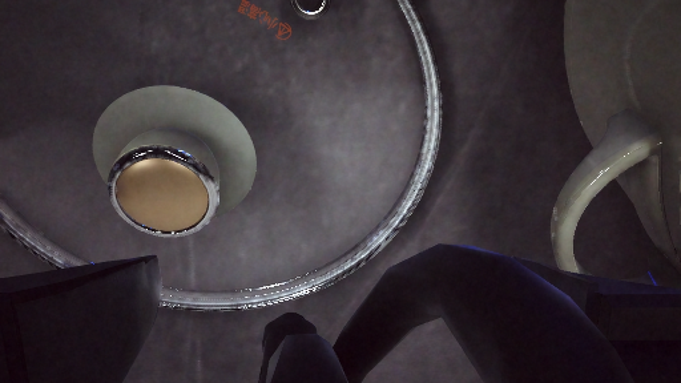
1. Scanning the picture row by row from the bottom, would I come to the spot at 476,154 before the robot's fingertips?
No.
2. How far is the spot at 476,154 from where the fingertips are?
17.0 cm.
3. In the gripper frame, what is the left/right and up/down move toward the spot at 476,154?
Right 7.5 cm; down 1.3 cm.
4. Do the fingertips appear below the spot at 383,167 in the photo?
Yes.
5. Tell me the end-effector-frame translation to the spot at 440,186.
Right 5.9 cm; down 3.1 cm; forward 15.7 cm.
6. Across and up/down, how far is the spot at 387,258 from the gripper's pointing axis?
Right 3.3 cm; down 7.8 cm.
